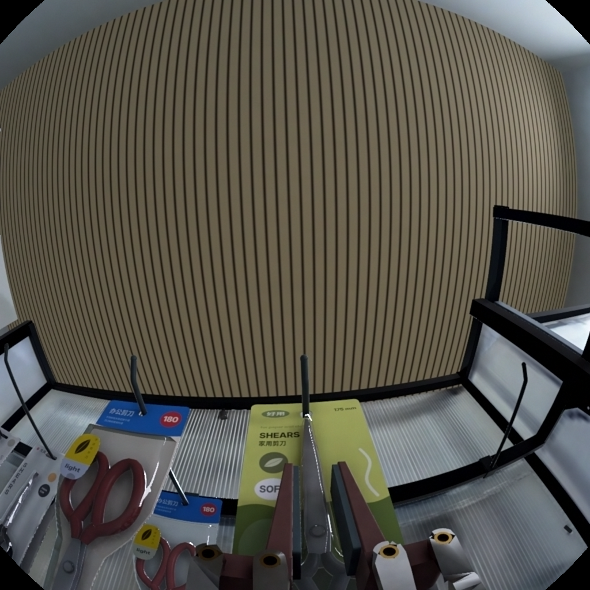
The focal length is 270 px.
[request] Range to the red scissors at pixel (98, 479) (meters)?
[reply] The red scissors at pixel (98, 479) sits about 0.103 m away.
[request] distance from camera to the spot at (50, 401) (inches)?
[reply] About 16.1 in.
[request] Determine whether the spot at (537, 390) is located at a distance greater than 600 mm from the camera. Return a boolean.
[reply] false
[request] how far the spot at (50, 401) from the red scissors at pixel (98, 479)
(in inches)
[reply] Around 22.7 in, point to point.
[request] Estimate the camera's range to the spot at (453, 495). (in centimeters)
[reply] It's 25.2 cm away.
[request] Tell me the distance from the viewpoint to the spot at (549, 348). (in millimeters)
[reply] Roughly 247 mm from the viewpoint.
